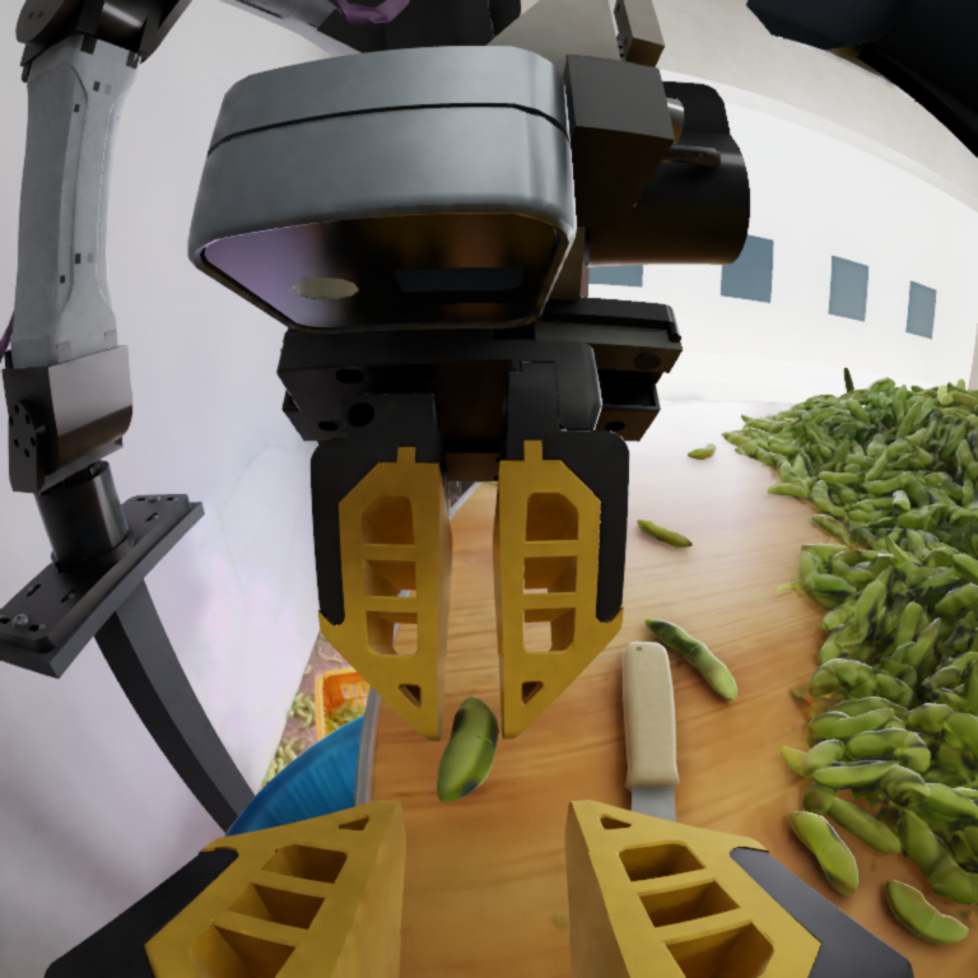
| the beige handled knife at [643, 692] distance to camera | 18cm. |
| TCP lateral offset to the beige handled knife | 7cm to the right. |
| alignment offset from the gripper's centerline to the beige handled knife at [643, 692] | 7cm to the right and 4cm down. |
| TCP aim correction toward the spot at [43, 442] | 25cm to the left and 7cm up. |
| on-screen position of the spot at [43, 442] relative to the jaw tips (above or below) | Above. |
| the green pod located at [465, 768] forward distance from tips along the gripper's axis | 1cm. |
